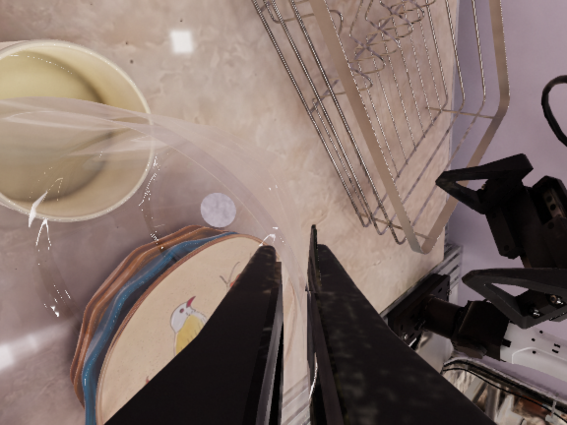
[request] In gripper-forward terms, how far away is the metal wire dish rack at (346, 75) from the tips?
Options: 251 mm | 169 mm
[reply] 251 mm
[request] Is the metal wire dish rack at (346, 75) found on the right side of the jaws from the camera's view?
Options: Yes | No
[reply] Yes
